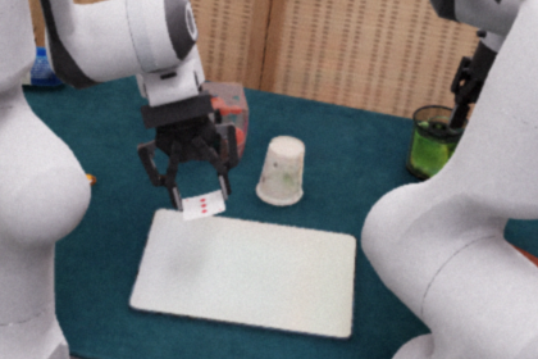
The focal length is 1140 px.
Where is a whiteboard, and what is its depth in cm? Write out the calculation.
Pixel: (317, 263)
Edges: (141, 258), (354, 288)
Size in pixels = √((354 - 141)² + (288 - 258)²) = 215 px
True size ≈ 30.4 cm
Depth = focal length · true size / size in pixels = 1140 · 30.4 / 215 = 161.2 cm
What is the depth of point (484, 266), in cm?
102.6
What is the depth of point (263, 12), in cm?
232.5
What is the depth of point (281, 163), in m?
1.708
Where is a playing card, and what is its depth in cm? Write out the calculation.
Pixel: (206, 201)
Edges: (183, 210), (223, 200)
Size in pixels = √((223 - 183)² + (210 - 200)²) = 41 px
True size ≈ 5.7 cm
Depth = focal length · true size / size in pixels = 1140 · 5.7 / 41 = 158.5 cm
